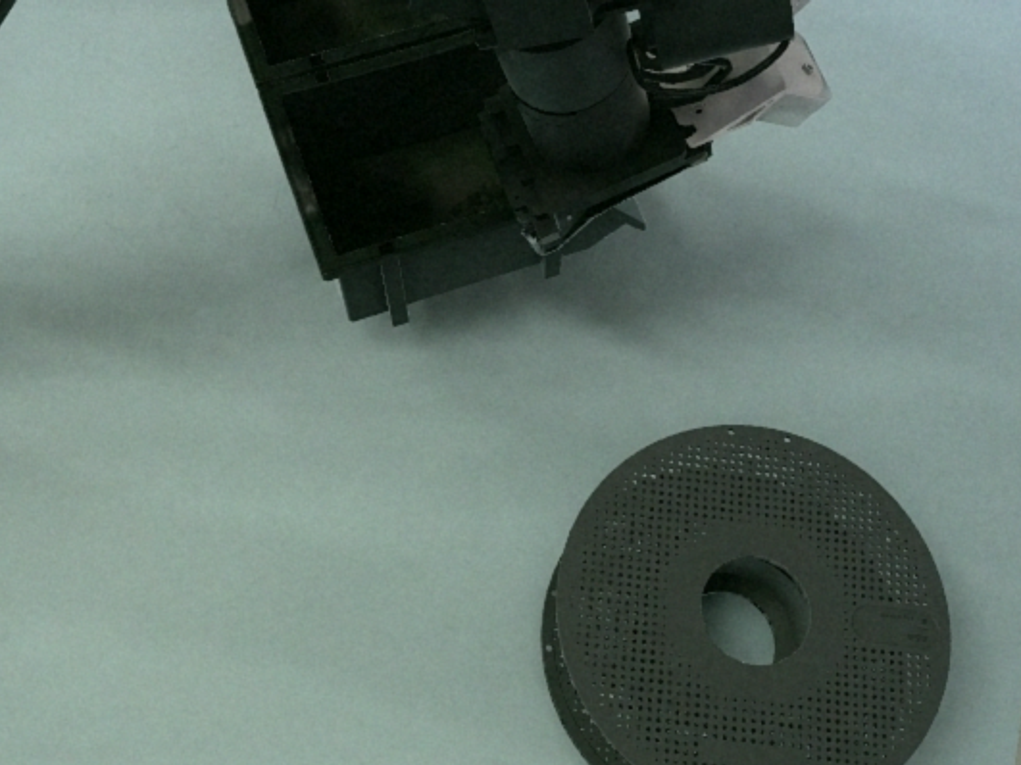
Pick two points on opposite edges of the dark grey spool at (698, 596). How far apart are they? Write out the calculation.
Physical size ~ 20.5 cm
Edges: (546, 596), (946, 596)
Size in the image = 946 - 546 = 400 px
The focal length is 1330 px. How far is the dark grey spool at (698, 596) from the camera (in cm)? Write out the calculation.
Depth = focal length * physical size / size in the image = 1330 * 20.5 / 400 = 68.2 cm
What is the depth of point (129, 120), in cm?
82.0
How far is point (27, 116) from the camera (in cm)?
81.3
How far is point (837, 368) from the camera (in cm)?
80.3
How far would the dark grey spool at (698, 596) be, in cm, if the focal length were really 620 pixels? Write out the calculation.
Depth = focal length * physical size / size in the image = 620 * 20.5 / 400 = 31.8 cm
